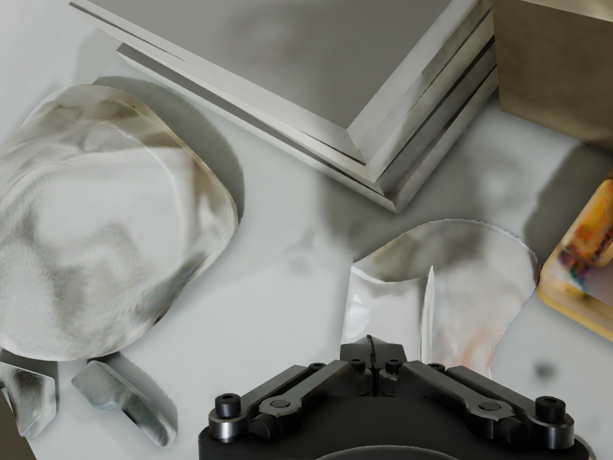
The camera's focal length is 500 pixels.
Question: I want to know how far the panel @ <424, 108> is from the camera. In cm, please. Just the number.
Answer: 27.6

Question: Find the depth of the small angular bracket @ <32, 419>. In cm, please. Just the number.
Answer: 32.5

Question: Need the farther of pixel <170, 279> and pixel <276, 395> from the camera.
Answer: pixel <170, 279>

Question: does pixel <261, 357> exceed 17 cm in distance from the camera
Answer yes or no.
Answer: yes

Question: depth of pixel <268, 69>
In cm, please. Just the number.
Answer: 26.8

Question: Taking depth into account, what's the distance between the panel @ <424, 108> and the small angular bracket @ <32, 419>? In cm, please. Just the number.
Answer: 31.1

